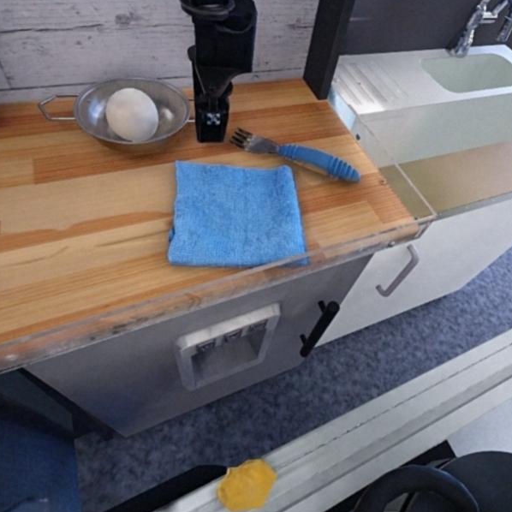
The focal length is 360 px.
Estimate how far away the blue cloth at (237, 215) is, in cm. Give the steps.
Actual size ≈ 10.6 cm
Endpoints: (174, 213), (302, 219)
Size in the image = sqrt((302 - 174)^2 + (219 - 213)^2) = 128 px
Depth = focal length * actual size / size in the image = 360 * 10.6 / 128 = 29.8 cm
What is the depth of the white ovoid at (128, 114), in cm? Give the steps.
Actual size ≈ 4.4 cm
Endpoints: (106, 114), (157, 114)
Size in the image = 157 - 106 = 51 px
Depth = focal length * actual size / size in the image = 360 * 4.4 / 51 = 31.1 cm
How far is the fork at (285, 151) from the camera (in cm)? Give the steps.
Actual size ≈ 12.7 cm
Endpoints: (239, 137), (359, 174)
Size in the image = sqrt((359 - 239)^2 + (174 - 137)^2) = 126 px
Depth = focal length * actual size / size in the image = 360 * 12.7 / 126 = 36.3 cm
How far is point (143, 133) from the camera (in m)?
0.33
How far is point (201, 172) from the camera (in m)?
0.33
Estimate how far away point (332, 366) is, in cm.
78.5
